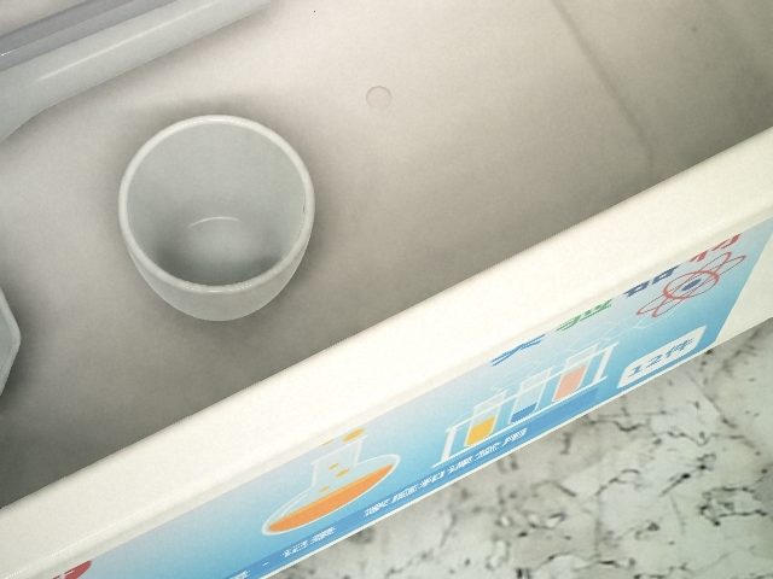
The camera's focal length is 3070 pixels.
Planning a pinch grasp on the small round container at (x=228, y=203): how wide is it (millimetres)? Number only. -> 45
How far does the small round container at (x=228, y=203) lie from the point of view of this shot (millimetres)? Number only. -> 722
